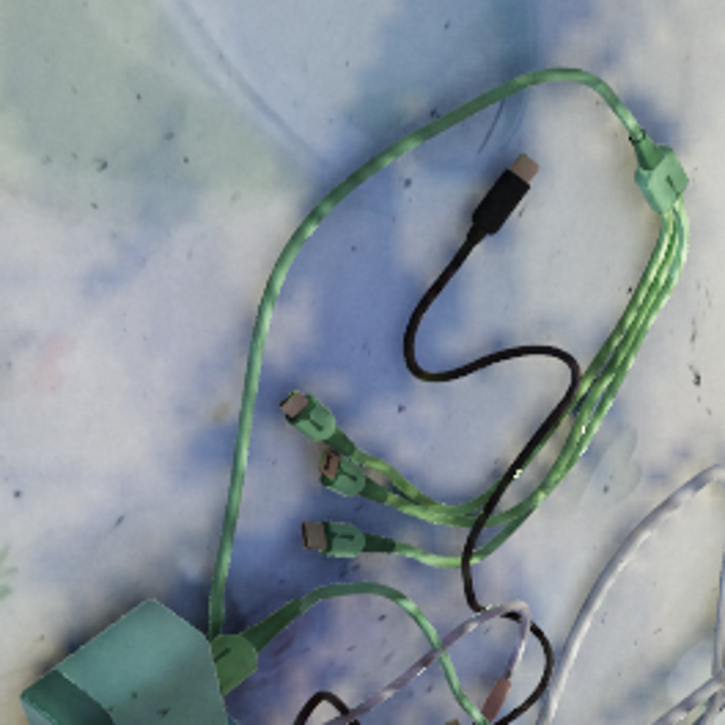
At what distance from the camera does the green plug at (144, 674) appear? approx. 419 mm
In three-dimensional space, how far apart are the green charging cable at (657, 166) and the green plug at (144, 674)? approx. 215 mm
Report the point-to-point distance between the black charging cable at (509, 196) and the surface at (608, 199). approx. 58 mm
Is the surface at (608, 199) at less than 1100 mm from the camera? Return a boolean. true
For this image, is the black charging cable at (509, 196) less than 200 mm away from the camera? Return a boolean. false
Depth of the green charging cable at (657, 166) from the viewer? approx. 494 mm
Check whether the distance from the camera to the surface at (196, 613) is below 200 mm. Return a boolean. false
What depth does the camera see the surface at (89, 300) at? approx. 387 mm
